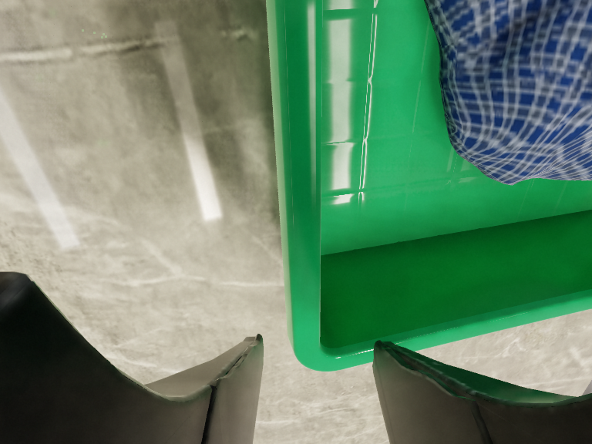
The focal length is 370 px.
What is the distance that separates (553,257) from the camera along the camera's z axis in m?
0.201

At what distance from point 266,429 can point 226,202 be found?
208mm

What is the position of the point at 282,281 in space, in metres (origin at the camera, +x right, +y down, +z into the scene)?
(-0.008, 0.034, 0.213)

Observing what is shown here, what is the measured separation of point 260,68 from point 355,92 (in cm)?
4.1

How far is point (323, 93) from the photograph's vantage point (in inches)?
6.16

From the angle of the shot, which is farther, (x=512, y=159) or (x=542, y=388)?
(x=542, y=388)

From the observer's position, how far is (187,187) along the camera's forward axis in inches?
6.68

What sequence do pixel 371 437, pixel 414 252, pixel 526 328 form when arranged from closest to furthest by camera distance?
pixel 414 252
pixel 526 328
pixel 371 437

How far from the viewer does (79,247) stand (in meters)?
0.173

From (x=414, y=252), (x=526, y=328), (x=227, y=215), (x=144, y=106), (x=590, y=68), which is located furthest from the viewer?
(x=526, y=328)

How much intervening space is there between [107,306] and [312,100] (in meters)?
0.162

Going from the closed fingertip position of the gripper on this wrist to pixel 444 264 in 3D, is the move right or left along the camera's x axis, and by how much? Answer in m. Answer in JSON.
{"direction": "right", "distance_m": 0.071}

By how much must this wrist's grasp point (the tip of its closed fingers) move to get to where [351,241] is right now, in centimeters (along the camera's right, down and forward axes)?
(2.2, -2.8, 7.7)

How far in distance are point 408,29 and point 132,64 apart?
0.108 m

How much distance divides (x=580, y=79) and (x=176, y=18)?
138mm

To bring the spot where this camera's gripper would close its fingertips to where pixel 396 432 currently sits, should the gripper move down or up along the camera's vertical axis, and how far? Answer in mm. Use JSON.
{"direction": "down", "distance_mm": 21}

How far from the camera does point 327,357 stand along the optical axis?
0.508 feet

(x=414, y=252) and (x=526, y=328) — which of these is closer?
(x=414, y=252)

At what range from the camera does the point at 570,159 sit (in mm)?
157

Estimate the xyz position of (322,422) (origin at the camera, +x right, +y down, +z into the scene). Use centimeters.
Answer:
(2.2, 16.5, 30.7)

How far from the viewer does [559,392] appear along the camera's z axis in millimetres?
380

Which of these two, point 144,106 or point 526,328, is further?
point 526,328

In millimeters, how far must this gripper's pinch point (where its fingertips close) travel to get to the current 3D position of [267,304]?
98

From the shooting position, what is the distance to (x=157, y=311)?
204 mm

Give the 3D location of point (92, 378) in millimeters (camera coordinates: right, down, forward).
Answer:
(-17, 13, 30)

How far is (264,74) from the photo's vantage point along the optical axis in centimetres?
15.1

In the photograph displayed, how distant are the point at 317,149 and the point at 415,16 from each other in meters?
0.087
